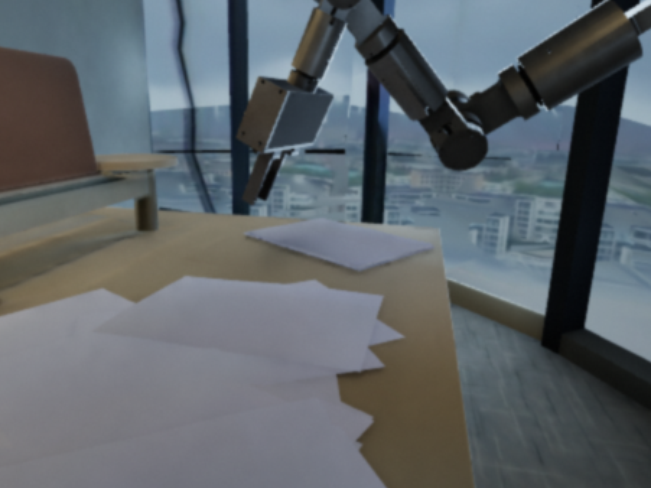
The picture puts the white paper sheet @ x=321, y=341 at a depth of 50.8 cm.
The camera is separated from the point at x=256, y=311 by 58.0 cm.
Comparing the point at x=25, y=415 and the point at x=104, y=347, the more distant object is the point at x=104, y=347.
